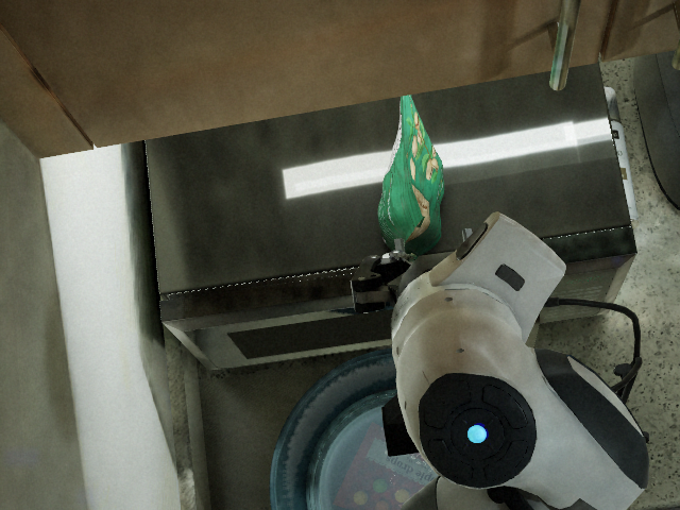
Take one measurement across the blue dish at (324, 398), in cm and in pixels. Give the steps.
Real span: about 20.2 cm
Edge pixels: (269, 500), (380, 349)
Span in the image = sqrt((380 - 269)^2 + (500 - 349)^2) = 187 px
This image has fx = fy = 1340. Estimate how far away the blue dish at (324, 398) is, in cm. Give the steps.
Depth = focal length * real span / span in the image = 1340 * 20.2 / 187 = 144.7 cm
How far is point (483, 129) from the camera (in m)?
1.359
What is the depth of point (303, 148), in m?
1.370
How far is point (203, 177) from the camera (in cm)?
137.1
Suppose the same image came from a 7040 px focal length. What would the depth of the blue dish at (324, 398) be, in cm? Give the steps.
Depth = focal length * real span / span in the image = 7040 * 20.2 / 187 = 760.5 cm
